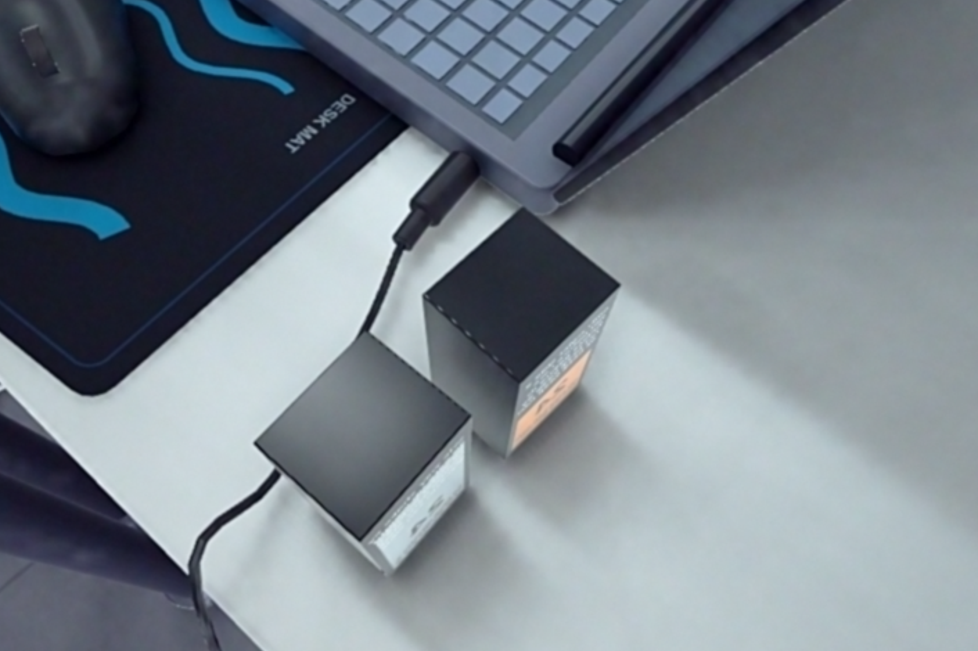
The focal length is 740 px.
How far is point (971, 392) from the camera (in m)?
0.225
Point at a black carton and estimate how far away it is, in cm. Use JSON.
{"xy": [506, 327], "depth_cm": 16.5}
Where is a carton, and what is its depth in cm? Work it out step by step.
Pixel: (374, 453)
Opposite edges: (319, 512), (437, 386)
Span in pixels = sqrt((437 - 319)**2 + (512 - 386)**2) = 173 px
Real span ~ 3.5 cm
Depth = focal length * real span / span in pixels = 740 * 3.5 / 173 = 15.0 cm
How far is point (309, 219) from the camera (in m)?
0.256
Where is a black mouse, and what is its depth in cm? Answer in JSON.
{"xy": [56, 36], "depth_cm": 25.4}
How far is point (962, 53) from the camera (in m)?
0.279
